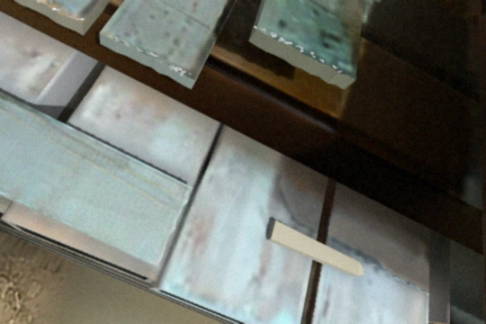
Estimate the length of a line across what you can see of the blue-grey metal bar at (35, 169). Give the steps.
Physical size ≈ 4.0 cm
Endpoints: (19, 204), (59, 121)
Size in the image = √((59 − 19)² + (204 − 121)²) = 92 px
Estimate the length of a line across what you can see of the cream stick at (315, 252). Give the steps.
Physical size ≈ 5.5 cm
Endpoints: (270, 229), (361, 275)
Size in the image = √((361 − 270)² + (275 − 229)²) = 102 px
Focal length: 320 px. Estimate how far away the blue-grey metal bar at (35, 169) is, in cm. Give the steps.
Depth = focal length × physical size ÷ size in the image = 320 × 4.0 ÷ 92 = 13.9 cm
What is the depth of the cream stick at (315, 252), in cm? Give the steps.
Depth = focal length × physical size ÷ size in the image = 320 × 5.5 ÷ 102 = 17.3 cm
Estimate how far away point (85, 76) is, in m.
0.201
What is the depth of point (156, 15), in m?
0.138
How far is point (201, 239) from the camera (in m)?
0.152
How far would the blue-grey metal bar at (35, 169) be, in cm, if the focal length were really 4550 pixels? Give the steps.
Depth = focal length × physical size ÷ size in the image = 4550 × 4.0 ÷ 92 = 197.8 cm
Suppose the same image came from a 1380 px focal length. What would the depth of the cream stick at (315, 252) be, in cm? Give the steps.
Depth = focal length × physical size ÷ size in the image = 1380 × 5.5 ÷ 102 = 74.4 cm
